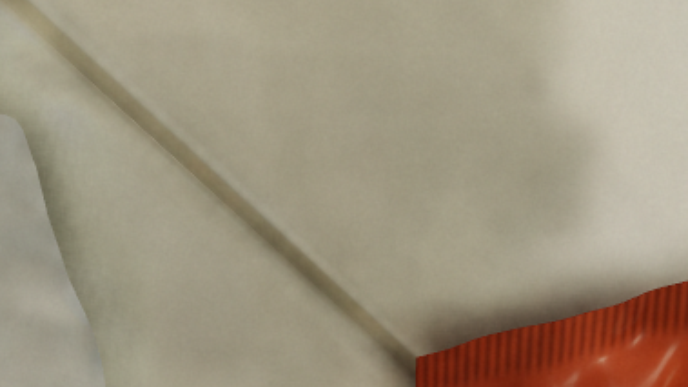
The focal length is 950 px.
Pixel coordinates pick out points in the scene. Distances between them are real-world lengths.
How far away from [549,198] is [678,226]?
0.57 inches

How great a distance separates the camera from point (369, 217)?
104mm

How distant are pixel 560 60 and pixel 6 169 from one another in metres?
0.06

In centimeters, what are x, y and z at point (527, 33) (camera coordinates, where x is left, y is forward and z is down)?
(-1.8, 9.3, -1.6)

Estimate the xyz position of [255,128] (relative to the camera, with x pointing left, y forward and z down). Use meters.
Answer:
(0.009, 0.101, -0.007)

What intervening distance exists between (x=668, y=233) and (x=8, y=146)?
0.07 m

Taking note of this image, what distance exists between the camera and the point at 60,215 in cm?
10.8

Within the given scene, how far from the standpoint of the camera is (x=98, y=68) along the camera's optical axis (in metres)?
0.10

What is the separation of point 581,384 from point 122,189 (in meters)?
0.06

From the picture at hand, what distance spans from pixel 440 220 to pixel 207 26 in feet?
0.10

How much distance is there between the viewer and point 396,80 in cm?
9.6

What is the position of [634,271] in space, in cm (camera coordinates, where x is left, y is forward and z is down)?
(-3.2, 10.3, 0.9)

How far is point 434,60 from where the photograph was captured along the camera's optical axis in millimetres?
95

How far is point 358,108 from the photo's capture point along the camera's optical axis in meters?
0.10

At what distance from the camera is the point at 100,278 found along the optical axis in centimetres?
11.1

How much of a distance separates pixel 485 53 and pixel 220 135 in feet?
0.09

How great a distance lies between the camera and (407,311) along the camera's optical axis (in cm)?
10.9

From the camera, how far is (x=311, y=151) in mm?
101
